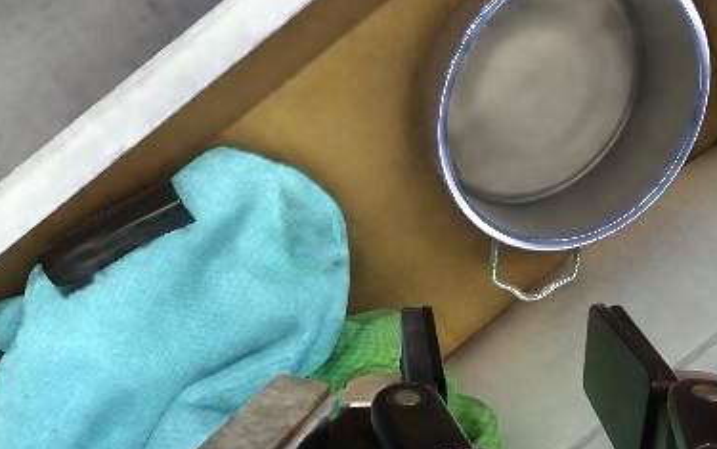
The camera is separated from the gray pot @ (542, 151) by 27.9 cm.
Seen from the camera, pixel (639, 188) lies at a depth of 26.6 cm.
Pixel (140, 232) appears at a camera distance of 24.0 cm.
